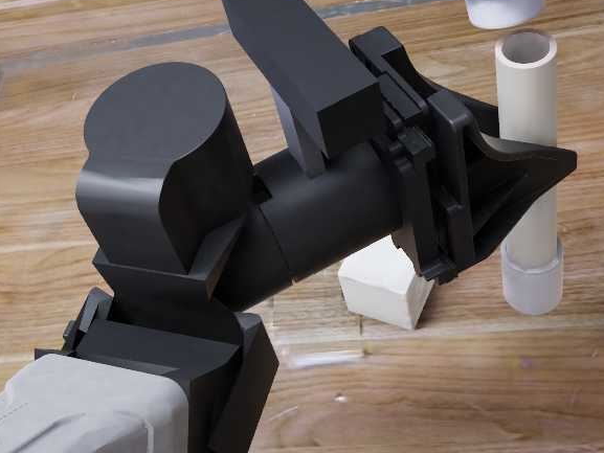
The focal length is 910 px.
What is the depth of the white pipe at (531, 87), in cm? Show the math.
True span ≈ 2.6 cm
Endpoints: (497, 87), (556, 88)
Span in pixels = √((556 − 497)² + (88 − 87)²) = 59 px
Distance from the camera = focal length × true span ÷ span in pixels = 910 × 2.6 ÷ 59 = 40.1 cm
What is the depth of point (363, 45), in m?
0.407
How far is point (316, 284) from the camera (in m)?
0.689
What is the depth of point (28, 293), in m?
0.755
